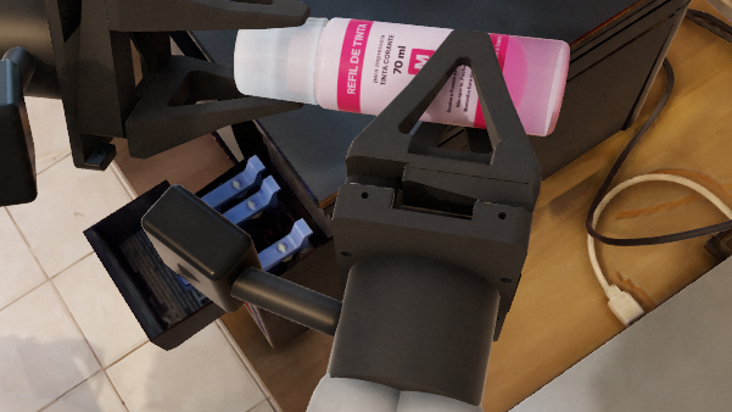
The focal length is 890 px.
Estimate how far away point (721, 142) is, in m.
0.660
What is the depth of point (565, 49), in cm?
34.4
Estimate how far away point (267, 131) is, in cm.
51.1
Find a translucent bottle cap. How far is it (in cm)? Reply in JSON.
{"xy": [275, 50], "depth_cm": 36.5}
